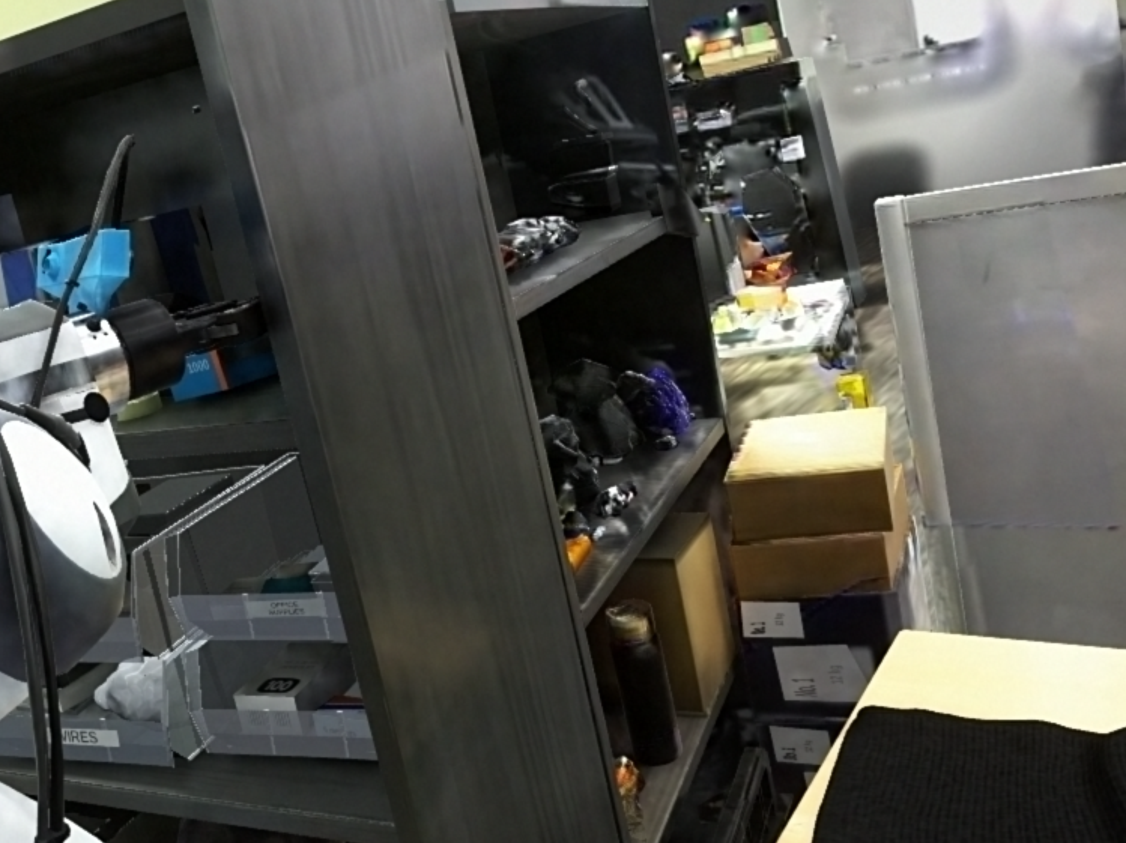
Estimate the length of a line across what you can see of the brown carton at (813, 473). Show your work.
Real size ≈ 27.8 cm
Edges: (724, 480), (894, 468)
Apparent size = √((894 − 724)² + (480 − 468)²) = 170 px
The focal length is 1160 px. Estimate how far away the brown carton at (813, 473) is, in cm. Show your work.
Depth = focal length × real size ÷ apparent size = 1160 × 27.8 ÷ 170 = 189.7 cm
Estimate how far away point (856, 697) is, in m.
1.800
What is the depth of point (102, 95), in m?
1.442
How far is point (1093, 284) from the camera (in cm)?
200.8
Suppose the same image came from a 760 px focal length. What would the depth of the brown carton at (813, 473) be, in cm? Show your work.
Depth = focal length × real size ÷ apparent size = 760 × 27.8 ÷ 170 = 124.3 cm
